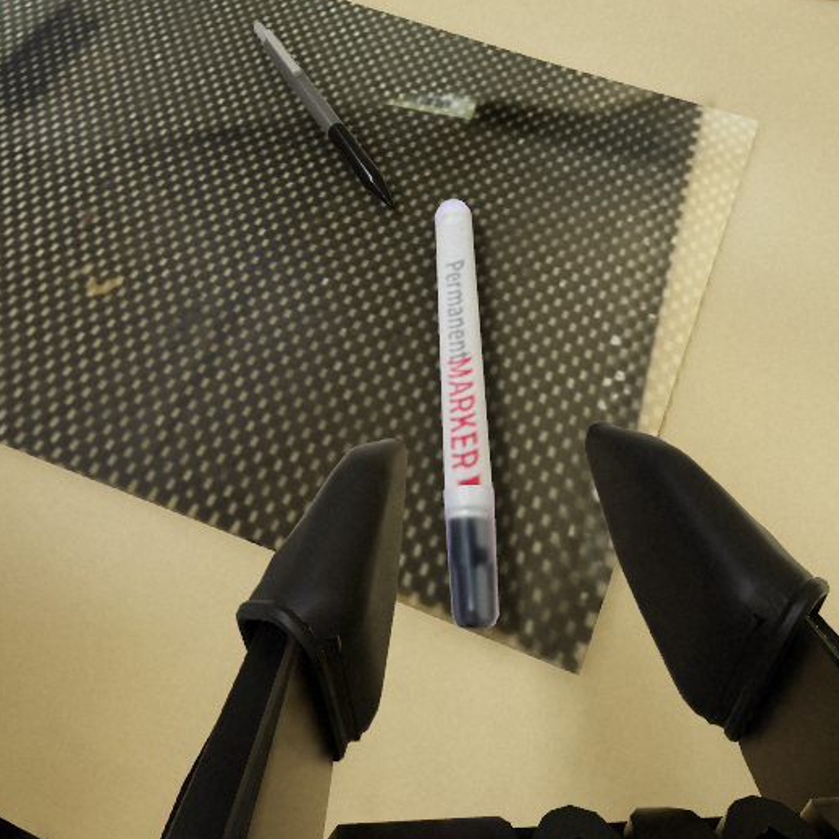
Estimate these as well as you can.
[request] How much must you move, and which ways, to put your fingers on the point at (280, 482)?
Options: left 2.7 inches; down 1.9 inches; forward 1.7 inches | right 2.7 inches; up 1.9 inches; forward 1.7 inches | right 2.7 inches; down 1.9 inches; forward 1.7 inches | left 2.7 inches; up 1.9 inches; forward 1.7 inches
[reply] left 2.7 inches; down 1.9 inches; forward 1.7 inches
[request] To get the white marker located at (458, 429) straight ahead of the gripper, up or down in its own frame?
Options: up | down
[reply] down
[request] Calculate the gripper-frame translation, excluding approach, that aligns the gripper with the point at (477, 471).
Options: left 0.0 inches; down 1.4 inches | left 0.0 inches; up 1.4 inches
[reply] left 0.0 inches; down 1.4 inches
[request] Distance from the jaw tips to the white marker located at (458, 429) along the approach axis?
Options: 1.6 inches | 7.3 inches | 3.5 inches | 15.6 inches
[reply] 1.6 inches
